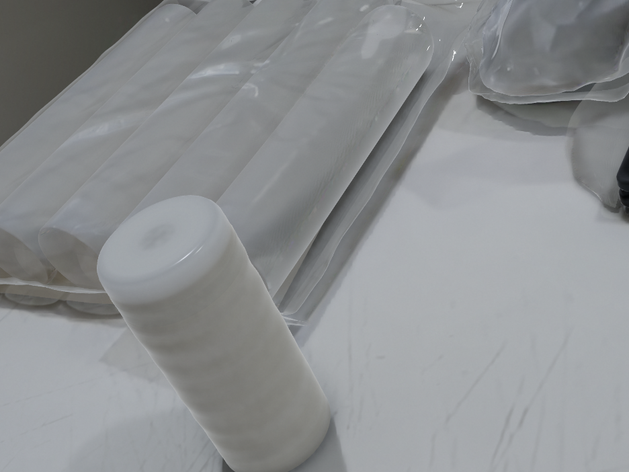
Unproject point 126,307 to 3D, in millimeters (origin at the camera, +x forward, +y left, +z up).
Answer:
(306, 69, -26)

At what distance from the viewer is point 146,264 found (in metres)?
0.302

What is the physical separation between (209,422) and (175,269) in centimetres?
8.1

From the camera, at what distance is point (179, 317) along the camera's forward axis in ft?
0.996

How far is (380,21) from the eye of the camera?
0.540 m

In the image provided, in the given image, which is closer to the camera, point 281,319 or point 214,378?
point 214,378

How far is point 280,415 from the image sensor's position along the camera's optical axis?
1.130ft

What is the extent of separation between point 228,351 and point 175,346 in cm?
2.0

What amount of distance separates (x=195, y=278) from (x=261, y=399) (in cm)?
6.5

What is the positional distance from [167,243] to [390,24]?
0.942 ft

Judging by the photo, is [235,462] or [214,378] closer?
[214,378]

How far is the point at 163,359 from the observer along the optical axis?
0.321 m

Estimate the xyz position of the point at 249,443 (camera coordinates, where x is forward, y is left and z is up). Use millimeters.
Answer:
(348, 27, -86)

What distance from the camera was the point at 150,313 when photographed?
0.993 ft

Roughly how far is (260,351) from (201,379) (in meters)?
0.025

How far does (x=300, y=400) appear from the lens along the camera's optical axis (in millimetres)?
351

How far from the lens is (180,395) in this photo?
340mm

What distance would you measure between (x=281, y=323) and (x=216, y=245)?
5.6 cm

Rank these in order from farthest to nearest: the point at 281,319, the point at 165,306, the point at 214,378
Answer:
1. the point at 281,319
2. the point at 214,378
3. the point at 165,306

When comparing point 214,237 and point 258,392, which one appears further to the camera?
point 258,392

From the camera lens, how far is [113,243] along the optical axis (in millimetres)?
322

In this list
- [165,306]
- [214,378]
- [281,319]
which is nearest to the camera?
[165,306]

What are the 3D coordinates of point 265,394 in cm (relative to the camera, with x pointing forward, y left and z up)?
(33.5, 2.0, -6.3)
